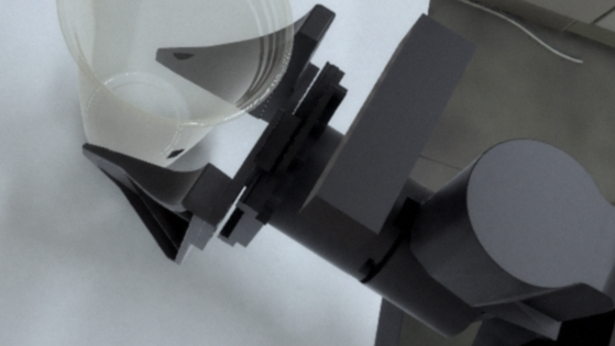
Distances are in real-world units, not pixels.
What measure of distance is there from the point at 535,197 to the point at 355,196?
7.1cm

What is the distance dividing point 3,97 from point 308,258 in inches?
8.45

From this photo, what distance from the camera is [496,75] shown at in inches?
64.32

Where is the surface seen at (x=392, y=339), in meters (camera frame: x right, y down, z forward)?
(0.151, 0.301, 1.331)

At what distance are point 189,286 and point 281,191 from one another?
14.6 centimetres

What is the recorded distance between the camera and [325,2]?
0.517m

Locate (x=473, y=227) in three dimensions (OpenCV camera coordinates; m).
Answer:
(0.059, 0.019, 0.264)

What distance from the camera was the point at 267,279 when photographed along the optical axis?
447mm

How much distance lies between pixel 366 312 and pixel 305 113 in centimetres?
18.9

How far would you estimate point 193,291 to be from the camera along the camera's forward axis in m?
0.429

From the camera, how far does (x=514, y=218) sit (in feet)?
0.884

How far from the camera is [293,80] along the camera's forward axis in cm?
36.1

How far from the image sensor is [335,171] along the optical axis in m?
0.251

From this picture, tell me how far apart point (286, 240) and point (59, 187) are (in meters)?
0.144

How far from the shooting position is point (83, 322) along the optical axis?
1.326ft

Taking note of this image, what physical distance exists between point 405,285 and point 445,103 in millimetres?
99

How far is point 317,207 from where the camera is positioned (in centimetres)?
25.5

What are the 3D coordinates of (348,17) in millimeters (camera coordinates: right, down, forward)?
(29, -114, 520)
